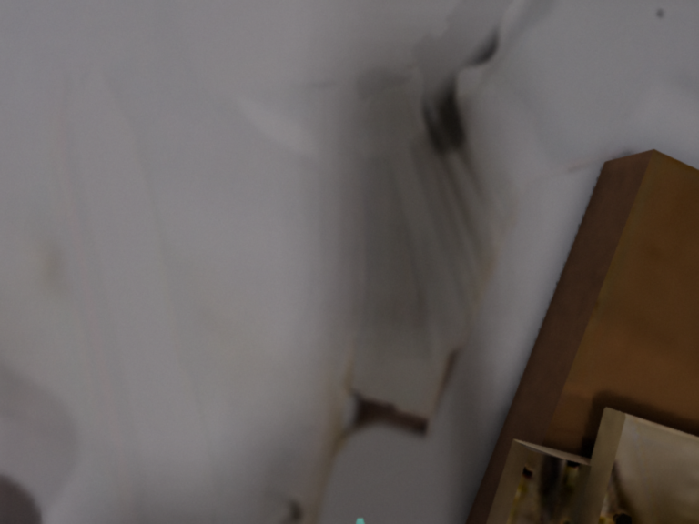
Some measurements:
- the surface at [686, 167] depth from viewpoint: 14.9 cm
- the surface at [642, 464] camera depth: 13.0 cm
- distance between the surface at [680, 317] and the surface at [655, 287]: 0.8 cm
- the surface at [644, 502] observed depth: 13.0 cm
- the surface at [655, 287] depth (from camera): 14.8 cm
